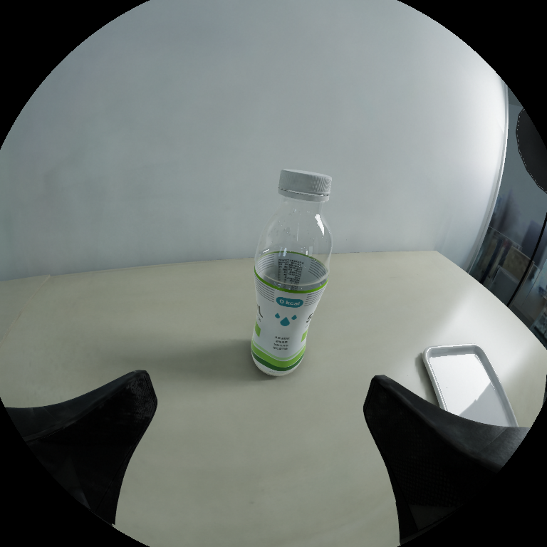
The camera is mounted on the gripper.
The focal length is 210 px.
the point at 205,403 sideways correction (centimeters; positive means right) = -7
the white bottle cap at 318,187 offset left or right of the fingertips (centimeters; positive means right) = 4
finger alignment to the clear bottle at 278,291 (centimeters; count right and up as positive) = 1, 2
